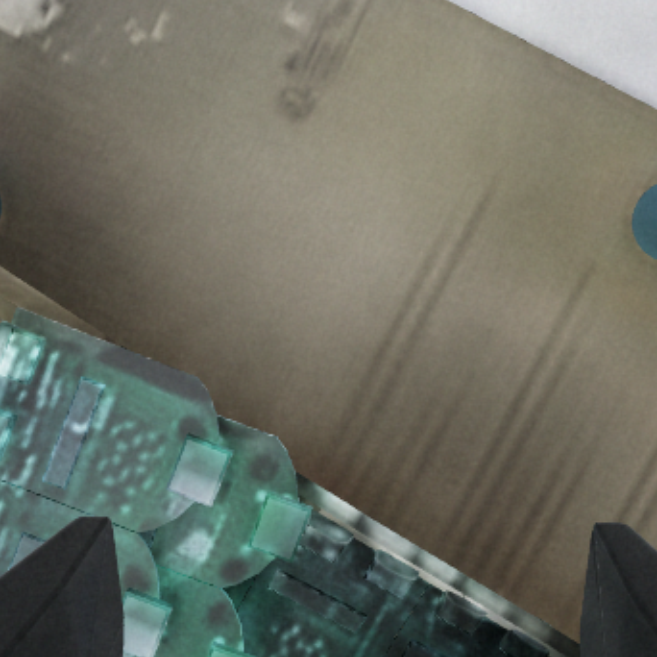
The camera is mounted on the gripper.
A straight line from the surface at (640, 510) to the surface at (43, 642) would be 21.4 cm long.
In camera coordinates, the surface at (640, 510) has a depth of 28.9 cm.
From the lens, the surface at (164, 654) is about 22.3 cm away.
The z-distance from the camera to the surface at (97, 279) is 28.6 cm.
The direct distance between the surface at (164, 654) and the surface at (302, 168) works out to 10.7 cm.
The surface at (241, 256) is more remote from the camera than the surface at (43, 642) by 18.9 cm.
